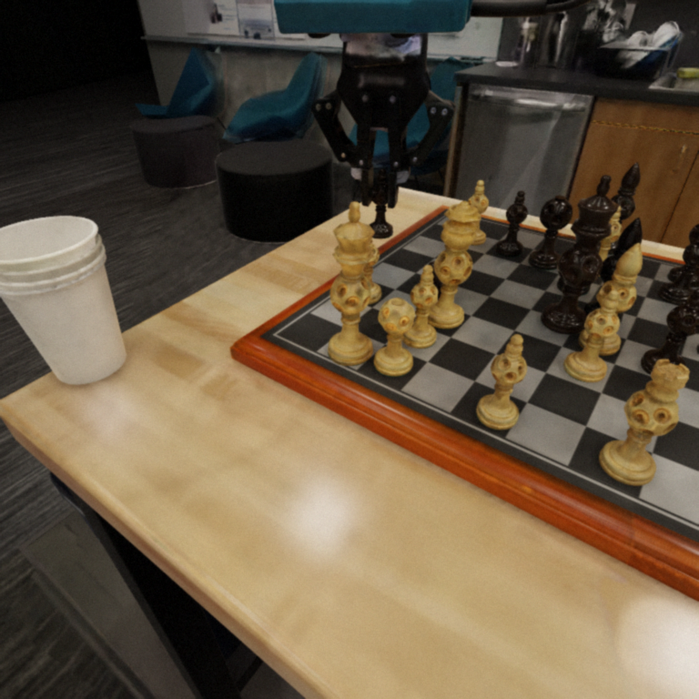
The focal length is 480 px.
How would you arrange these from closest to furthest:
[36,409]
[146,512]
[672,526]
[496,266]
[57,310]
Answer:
1. [672,526]
2. [146,512]
3. [57,310]
4. [36,409]
5. [496,266]

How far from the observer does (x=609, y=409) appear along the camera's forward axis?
1.082 feet

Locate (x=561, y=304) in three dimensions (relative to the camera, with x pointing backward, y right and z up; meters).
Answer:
(-0.401, 0.177, 0.038)

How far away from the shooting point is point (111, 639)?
1151 mm

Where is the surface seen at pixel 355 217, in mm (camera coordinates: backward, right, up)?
(-311, 4, 85)

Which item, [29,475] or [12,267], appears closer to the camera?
[12,267]

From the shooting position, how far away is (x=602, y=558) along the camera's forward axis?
26.7 cm

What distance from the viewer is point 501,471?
0.957 feet

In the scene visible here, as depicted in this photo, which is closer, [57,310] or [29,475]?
[57,310]

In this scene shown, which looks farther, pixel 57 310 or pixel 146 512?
pixel 57 310

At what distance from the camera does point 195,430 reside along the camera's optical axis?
1.144ft

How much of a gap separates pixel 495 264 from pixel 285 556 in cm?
36.1

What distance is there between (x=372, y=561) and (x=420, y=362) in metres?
0.157

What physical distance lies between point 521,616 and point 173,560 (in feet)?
0.626

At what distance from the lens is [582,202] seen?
1.156ft

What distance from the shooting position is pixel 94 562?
1.306 metres

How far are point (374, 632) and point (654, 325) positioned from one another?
1.116ft

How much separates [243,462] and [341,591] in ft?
0.360

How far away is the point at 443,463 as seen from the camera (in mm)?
313

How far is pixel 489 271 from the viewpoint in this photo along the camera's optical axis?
48.7 cm

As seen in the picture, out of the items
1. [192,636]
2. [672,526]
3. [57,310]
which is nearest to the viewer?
[672,526]

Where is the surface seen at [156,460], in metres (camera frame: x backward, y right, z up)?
(-0.327, -0.132, -0.076)

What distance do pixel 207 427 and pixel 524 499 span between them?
221 mm
